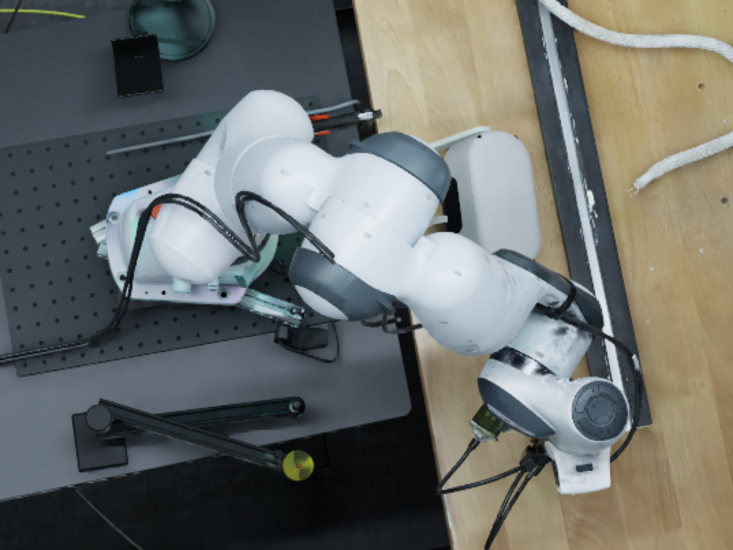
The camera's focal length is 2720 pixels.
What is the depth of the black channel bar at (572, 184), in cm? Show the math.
Actual size ~ 7.1 cm
Edges: (551, 189), (603, 179)
Size in the image = sqrt((603 - 551)**2 + (189 - 179)**2) = 53 px
Distance from the camera = focal length * actual size / size in the image = 2720 * 7.1 / 53 = 364.4 cm
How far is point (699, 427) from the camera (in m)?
3.597
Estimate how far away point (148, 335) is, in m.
3.570
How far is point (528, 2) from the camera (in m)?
3.700
